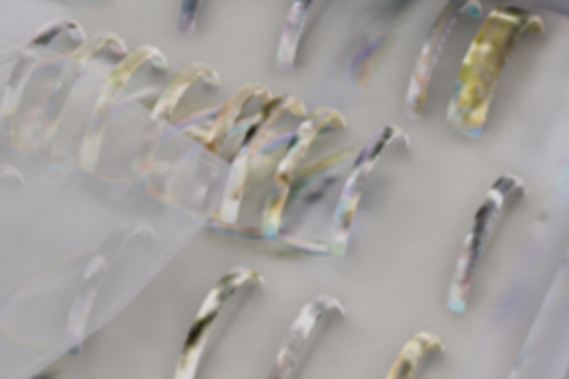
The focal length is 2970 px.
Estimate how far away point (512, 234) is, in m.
1.135
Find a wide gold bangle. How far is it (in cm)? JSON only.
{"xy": [478, 78], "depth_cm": 116.2}
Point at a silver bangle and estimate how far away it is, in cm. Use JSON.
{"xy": [467, 266], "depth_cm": 110.3}
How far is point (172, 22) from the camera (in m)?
1.210
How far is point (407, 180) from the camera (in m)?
1.153
